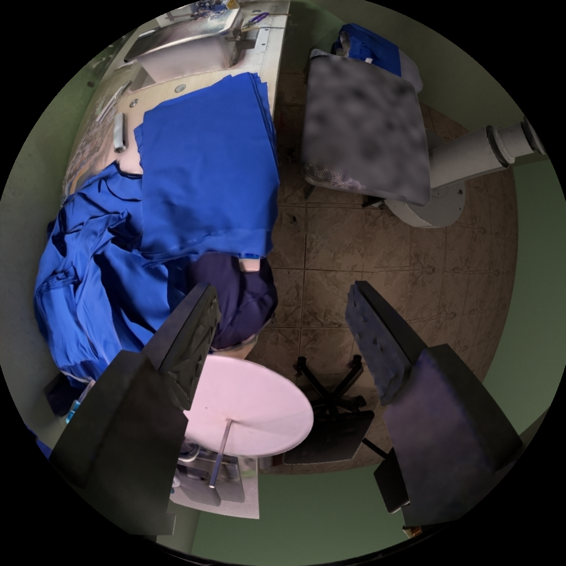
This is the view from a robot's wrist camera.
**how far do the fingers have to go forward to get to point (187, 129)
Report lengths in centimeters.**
Still 27.8 centimeters.

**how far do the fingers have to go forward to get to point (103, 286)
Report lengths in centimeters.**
Still 11.7 centimeters.

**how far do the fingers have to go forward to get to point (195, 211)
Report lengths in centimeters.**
Still 22.7 centimeters.

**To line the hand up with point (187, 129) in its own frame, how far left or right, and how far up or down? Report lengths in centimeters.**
Aligning the claw with point (187, 129) in the tool frame takes 15.6 centimeters to the left and 16.2 centimeters up.

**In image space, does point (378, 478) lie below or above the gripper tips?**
Point (378, 478) appears below the gripper tips in the image.

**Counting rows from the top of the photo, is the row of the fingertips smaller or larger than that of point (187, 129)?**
The row number is larger for the fingertips.

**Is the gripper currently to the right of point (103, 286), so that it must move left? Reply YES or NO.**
YES

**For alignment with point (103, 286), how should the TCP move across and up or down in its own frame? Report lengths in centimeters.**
The in-plane displacement from the gripper axis to point (103, 286) amounts to 23.4 centimeters to the left and 5.1 centimeters down.

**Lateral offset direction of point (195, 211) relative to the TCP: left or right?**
From what I can see, left.

